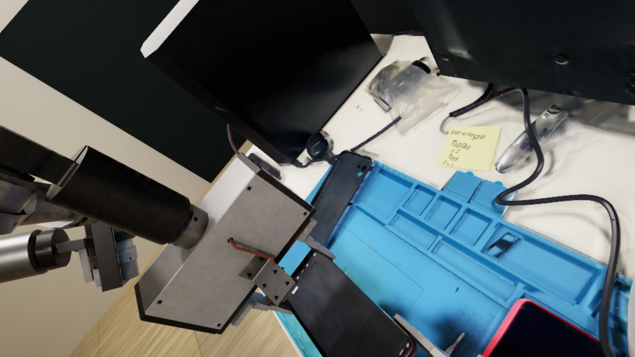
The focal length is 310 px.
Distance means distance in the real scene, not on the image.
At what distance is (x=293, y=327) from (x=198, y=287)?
263 mm

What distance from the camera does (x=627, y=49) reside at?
0.262 metres

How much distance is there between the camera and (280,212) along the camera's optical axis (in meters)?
0.281

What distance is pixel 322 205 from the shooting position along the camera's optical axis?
565mm

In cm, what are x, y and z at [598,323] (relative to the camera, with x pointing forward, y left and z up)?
(28.2, -25.8, -13.3)

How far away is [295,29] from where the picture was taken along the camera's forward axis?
57.2 centimetres

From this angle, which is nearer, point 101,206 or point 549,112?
point 101,206

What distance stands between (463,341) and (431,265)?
9.1 cm

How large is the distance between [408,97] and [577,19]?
30.8 cm

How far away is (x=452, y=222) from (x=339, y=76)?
0.397 m

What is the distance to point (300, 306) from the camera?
366mm

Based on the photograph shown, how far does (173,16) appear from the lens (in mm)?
568

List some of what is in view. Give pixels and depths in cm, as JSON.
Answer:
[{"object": "black rounded gadget", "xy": [314, 145], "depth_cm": 64.5}, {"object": "black power cable", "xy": [604, 342], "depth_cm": 26.0}, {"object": "yellow sticky note", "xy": [474, 153], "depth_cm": 44.5}, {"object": "small dark rectangular plate", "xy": [493, 250], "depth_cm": 36.4}]

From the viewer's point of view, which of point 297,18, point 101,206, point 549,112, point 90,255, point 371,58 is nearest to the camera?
point 101,206

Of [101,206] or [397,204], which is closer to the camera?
[101,206]

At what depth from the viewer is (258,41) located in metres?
0.549

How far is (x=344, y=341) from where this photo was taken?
1.023 feet

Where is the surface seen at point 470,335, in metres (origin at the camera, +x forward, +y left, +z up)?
(0.338, -0.168, -0.172)
